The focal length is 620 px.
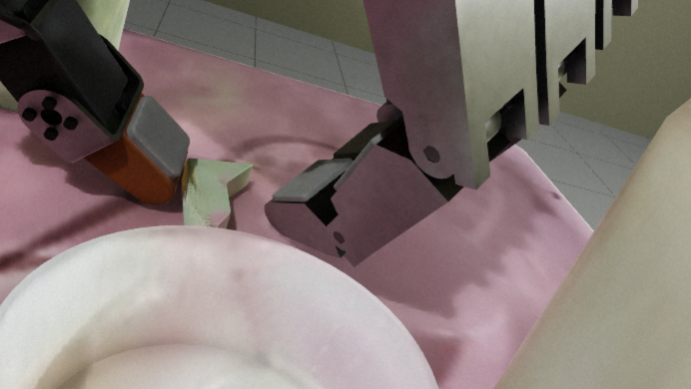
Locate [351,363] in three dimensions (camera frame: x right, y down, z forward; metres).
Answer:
(0.002, 0.043, 0.158)

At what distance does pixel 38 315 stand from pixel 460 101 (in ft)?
0.326

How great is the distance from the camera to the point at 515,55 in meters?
0.147

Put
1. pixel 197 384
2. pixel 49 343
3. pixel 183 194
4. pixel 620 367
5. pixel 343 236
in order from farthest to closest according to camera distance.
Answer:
pixel 183 194 > pixel 343 236 > pixel 197 384 > pixel 49 343 > pixel 620 367

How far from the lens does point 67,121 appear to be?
18.8 centimetres

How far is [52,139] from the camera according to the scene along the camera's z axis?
0.193 metres

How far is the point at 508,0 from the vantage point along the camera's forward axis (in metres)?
0.138

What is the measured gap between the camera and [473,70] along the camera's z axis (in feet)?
0.444

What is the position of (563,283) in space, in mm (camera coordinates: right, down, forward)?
(43, 18, 123)

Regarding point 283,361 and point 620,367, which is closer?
point 620,367

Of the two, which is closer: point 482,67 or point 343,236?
point 482,67

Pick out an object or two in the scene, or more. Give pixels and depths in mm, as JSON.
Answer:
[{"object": "pale green fragment", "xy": [203, 202], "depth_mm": 220}]

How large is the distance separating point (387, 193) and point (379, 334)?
0.041 m

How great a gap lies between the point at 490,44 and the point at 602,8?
0.216 ft

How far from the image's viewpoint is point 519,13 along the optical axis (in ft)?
0.470

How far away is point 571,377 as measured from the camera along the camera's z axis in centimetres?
10.1

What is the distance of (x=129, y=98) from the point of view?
0.215 meters
